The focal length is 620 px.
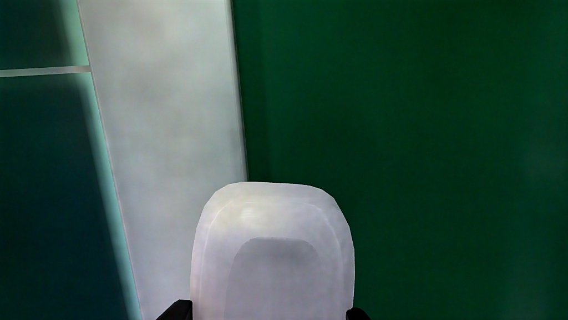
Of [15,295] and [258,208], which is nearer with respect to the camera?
[258,208]

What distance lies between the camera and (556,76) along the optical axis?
166 millimetres

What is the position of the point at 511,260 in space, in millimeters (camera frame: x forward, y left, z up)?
(193, -71, -31)

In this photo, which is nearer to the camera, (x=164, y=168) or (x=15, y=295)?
(x=164, y=168)

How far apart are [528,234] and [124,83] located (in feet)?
0.418

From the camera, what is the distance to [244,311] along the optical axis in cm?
10.6

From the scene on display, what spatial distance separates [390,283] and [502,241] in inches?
1.46

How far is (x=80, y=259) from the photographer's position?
18.9cm

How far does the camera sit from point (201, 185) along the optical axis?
0.175 metres

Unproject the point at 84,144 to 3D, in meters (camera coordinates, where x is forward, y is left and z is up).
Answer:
(0.171, 0.055, 0.004)

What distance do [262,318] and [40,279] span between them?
11.2 centimetres

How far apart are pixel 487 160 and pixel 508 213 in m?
0.020

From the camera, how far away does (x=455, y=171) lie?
0.179 meters

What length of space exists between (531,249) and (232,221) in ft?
0.416

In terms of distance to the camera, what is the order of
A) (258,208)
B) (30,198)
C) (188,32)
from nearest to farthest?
1. (258,208)
2. (188,32)
3. (30,198)

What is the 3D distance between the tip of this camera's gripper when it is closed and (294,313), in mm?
10

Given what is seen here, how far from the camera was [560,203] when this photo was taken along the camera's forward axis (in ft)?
0.602

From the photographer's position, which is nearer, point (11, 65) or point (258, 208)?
point (258, 208)

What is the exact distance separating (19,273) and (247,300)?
115mm

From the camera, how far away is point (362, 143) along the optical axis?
0.175m

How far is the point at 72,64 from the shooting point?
0.161 meters

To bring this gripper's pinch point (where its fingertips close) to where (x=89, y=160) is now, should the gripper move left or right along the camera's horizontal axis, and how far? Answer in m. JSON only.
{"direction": "left", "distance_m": 0.052}

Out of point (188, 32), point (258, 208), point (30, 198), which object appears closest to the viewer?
point (258, 208)

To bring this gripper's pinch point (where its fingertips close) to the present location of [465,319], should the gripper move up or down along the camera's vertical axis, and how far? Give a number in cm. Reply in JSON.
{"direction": "down", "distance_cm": 2.1}

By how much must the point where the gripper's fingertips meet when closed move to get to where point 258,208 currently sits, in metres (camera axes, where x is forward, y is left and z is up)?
(-0.015, 0.001, 0.023)

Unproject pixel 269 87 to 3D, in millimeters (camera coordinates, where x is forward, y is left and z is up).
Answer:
(168, 4, 20)

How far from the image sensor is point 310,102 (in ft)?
0.556
